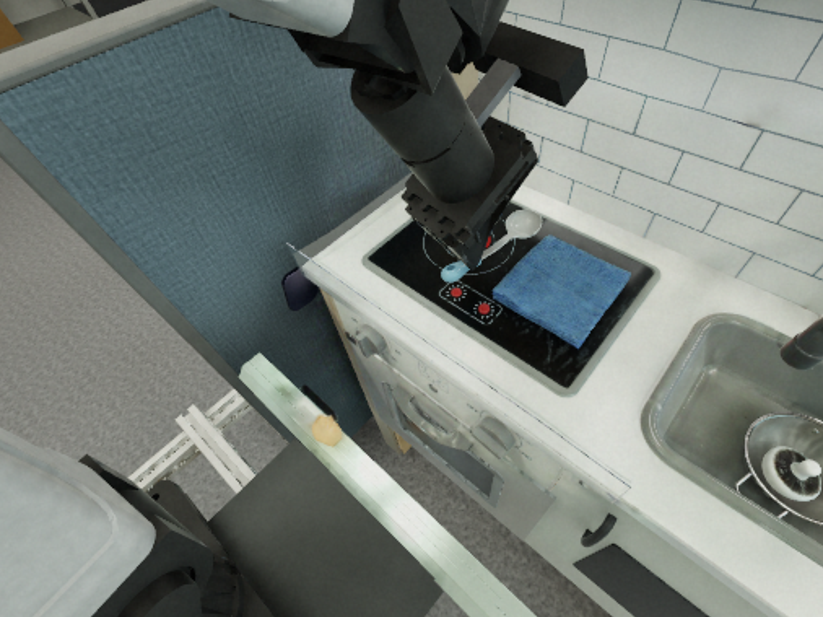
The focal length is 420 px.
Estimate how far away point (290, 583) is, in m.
0.303
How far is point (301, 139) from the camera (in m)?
0.498
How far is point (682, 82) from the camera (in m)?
0.360
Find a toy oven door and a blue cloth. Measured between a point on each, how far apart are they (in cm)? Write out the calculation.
Toy oven door: at (461, 464), depth ≈ 64.3 cm
Blue cloth: at (563, 288), depth ≈ 43.5 cm
Difference in the image plane ≈ 26.8 cm
Depth difference = 64.3 - 43.5 = 20.8 cm
Total distance = sqrt(difference in the image plane^2 + depth difference^2) = sqrt(26.8^2 + 20.8^2) = 33.9 cm
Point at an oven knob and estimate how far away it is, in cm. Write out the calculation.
Position in the image: (485, 435)
Edges: (478, 422), (510, 450)
Apparent size = sqrt((510 - 478)^2 + (450 - 422)^2) = 43 px
Actual size ≈ 4.1 cm
Distance = focal length * actual size / apparent size = 420 * 4.1 / 43 = 40.0 cm
